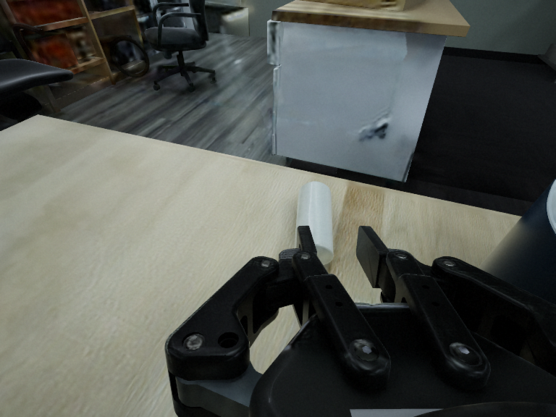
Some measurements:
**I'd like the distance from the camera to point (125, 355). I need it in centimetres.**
18.2 cm

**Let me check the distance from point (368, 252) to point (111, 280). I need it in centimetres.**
20.2 cm

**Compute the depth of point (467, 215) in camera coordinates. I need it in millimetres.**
283 mm

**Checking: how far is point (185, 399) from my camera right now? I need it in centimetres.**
7.8 cm

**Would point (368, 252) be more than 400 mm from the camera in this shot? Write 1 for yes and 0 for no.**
0

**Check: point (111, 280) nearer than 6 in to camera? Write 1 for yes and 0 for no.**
0

